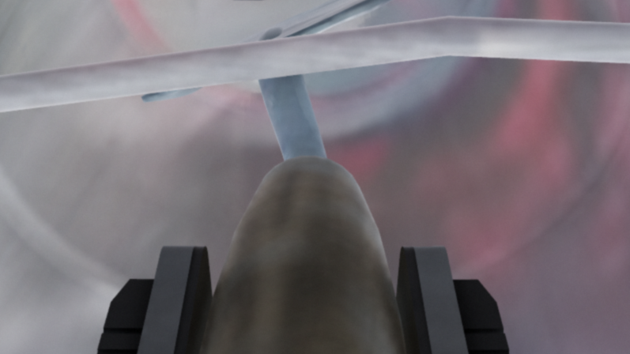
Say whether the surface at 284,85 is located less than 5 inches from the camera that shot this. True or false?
False.
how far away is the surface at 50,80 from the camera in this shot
5.1 inches.
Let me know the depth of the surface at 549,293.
12.3 inches.
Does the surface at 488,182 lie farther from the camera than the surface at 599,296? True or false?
True.
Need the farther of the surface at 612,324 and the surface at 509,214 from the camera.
The surface at 509,214.
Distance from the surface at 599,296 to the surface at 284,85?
6.0 inches.
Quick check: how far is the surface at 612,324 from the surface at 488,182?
3.5 inches.
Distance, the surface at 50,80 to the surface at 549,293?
9.2 inches.
